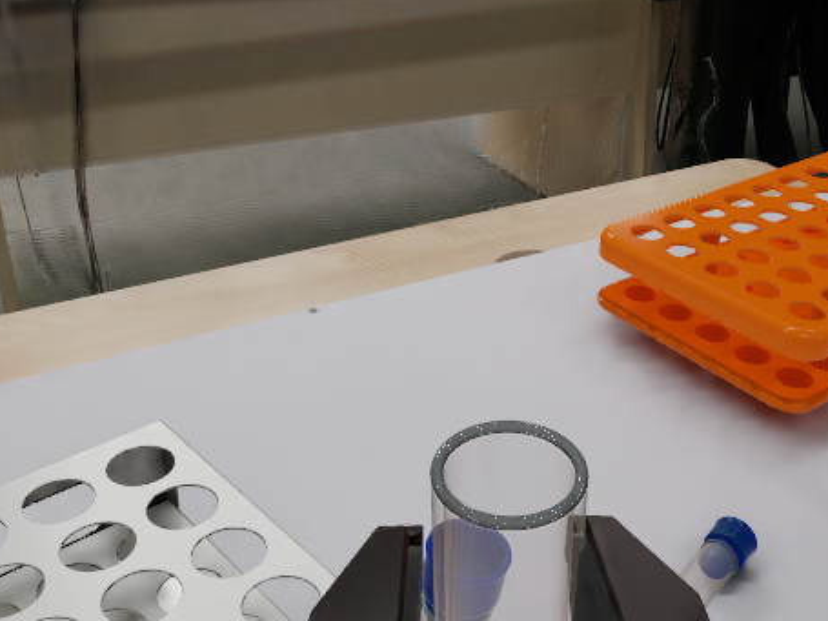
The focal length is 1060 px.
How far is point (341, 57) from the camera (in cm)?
172.2
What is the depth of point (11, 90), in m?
1.498
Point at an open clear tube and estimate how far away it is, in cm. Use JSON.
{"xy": [503, 496], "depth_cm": 11.1}
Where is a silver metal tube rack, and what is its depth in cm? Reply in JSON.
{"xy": [164, 556], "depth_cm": 26.3}
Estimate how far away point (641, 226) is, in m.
0.504
